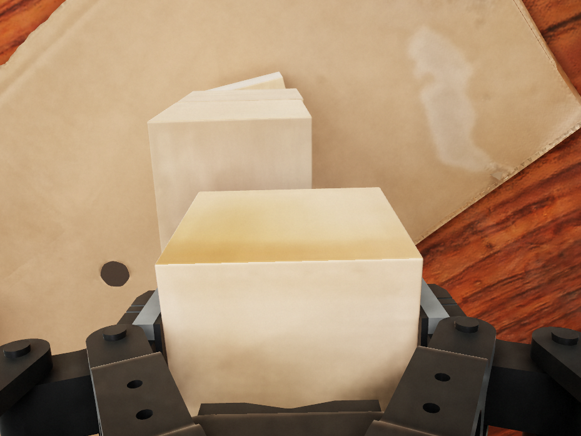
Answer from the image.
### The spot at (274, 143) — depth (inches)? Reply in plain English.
Somewhere near 7.3 in.

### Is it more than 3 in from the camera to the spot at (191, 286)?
Yes

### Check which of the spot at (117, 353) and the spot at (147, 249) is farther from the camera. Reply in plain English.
The spot at (147, 249) lies farther out.

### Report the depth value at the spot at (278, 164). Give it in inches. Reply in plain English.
Approximately 7.4 in.

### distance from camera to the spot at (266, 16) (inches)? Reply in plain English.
13.4 in from the camera.

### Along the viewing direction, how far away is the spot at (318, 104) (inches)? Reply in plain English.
I'd say 14.2 in.

